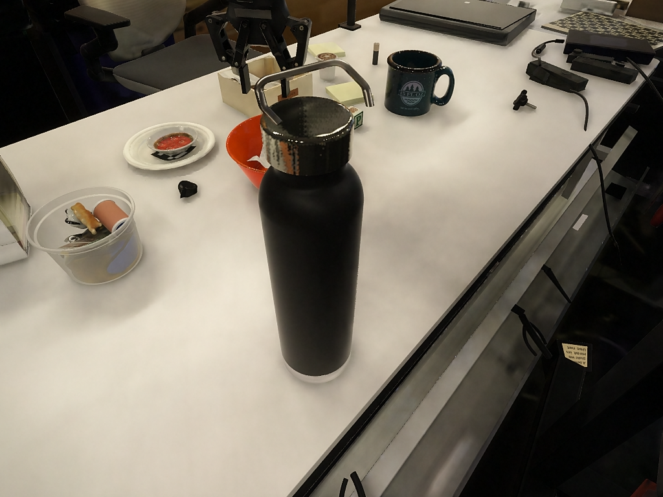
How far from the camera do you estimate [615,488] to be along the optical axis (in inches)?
30.58

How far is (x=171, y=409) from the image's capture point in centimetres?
37.8

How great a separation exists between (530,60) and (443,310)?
852 millimetres

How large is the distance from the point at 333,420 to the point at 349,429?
3.1cm

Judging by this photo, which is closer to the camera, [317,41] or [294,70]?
[294,70]

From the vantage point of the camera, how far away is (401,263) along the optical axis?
512mm

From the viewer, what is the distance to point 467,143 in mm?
720

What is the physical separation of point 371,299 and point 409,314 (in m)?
0.047

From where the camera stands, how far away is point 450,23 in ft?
3.650

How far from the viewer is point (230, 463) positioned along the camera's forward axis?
1.134ft

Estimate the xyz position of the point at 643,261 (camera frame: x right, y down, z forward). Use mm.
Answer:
(1244, 50, 1582)

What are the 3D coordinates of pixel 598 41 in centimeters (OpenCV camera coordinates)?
(67.4, -52.4, 100.3)

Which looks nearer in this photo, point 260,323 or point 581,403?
point 260,323

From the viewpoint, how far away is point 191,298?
0.470m

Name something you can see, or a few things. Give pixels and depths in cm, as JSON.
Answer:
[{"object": "dark mug", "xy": [403, 83], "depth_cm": 74.1}, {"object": "black laptop", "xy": [500, 21], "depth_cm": 111.4}, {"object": "black water bottle", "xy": [306, 318], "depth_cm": 31.6}]

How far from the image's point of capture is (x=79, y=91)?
6.062 ft

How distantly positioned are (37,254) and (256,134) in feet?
1.152
